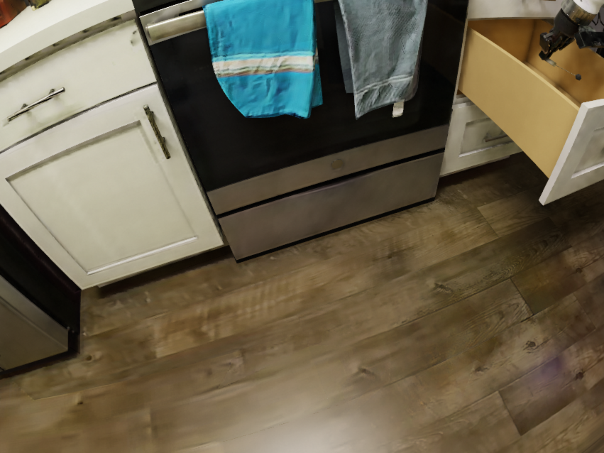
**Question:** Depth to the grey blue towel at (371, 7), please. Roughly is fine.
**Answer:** Approx. 66 cm.

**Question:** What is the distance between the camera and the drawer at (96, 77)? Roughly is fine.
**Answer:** Approx. 67 cm.

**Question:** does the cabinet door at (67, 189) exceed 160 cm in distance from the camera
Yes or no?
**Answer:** No.

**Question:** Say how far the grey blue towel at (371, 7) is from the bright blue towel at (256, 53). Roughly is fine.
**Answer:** Approx. 25 cm.

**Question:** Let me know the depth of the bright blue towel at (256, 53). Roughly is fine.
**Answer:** Approx. 68 cm.

